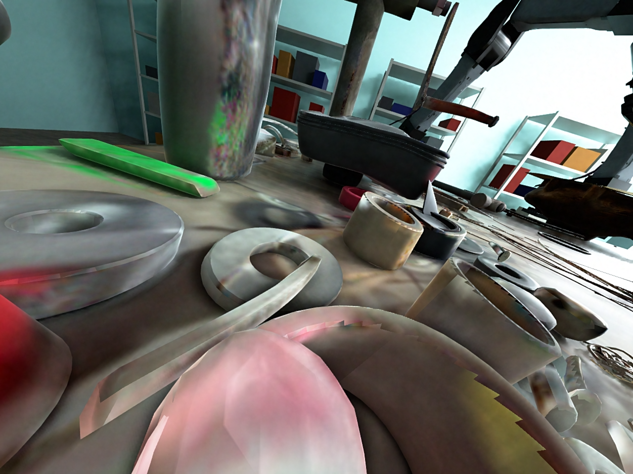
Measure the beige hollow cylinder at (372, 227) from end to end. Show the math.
Actual size ~ 3.3 cm
Edge pixels: (351, 216), (412, 249)
Size in the image = sqrt((412 - 351)**2 + (249 - 216)**2) = 69 px
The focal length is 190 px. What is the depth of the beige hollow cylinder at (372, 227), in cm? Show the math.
Depth = focal length * actual size / size in the image = 190 * 3.3 / 69 = 9.1 cm
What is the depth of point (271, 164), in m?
0.222
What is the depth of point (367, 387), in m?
0.040
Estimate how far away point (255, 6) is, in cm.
9.0
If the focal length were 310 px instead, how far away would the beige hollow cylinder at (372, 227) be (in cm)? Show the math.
Depth = focal length * actual size / size in the image = 310 * 3.3 / 69 = 14.8 cm
